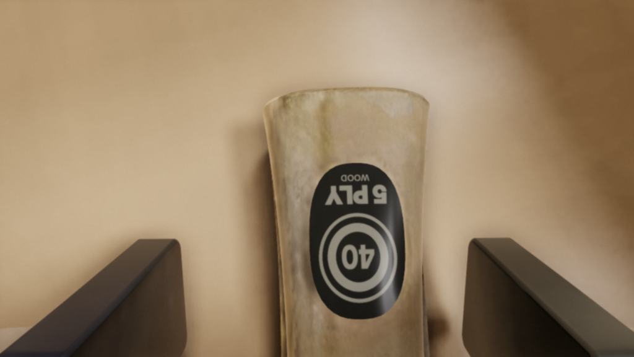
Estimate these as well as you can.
fingertip approach distance the point at (618, 88) (cm):
3.1
fingertip approach distance the point at (3, 71) (cm):
3.4
fingertip approach distance the point at (456, 103) (cm):
2.9
the point at (456, 103) in-plane TCP correction (cm; count right and down as positive):
3.2, -3.3
lateral and vertical TCP move to the point at (3, 71) (cm; count right and down as positive):
-8.0, -4.0
the point at (618, 88) alignment move from the gripper axis (cm; count right and down as positive):
7.2, -3.6
